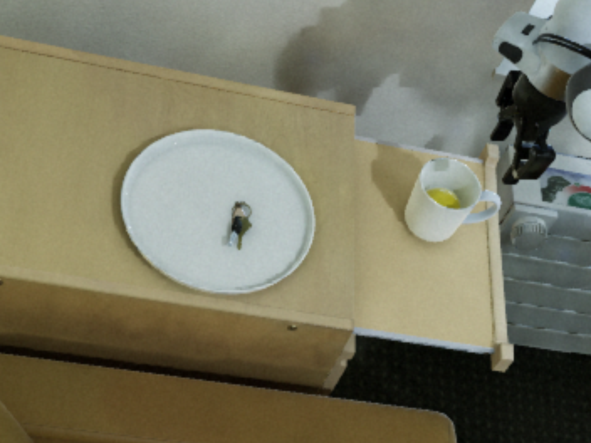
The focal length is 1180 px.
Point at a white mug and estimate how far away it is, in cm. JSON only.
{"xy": [442, 218], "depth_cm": 167.2}
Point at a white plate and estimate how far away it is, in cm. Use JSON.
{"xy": [165, 188], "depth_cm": 160.4}
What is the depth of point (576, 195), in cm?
198.7
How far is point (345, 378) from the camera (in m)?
2.381
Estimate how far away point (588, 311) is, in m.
2.230
